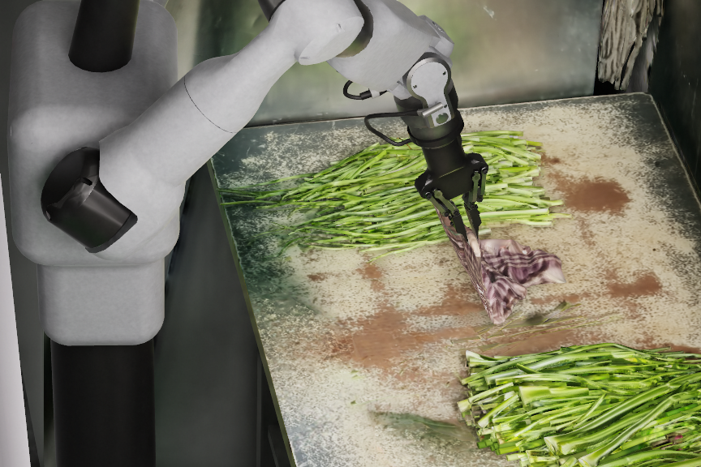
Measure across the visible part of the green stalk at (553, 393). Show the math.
Physical size ≈ 8.6 cm
Edges: (521, 396), (588, 391)
Size in pixels = √((588 - 521)² + (396 - 391)²) = 67 px
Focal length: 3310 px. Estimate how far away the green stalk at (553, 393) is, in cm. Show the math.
Depth = focal length · physical size / size in pixels = 3310 · 8.6 / 67 = 424.9 cm
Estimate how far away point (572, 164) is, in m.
4.57
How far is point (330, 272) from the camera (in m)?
4.36
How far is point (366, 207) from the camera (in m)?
4.47
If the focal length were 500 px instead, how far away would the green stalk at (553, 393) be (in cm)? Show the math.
Depth = focal length · physical size / size in pixels = 500 · 8.6 / 67 = 64.2 cm
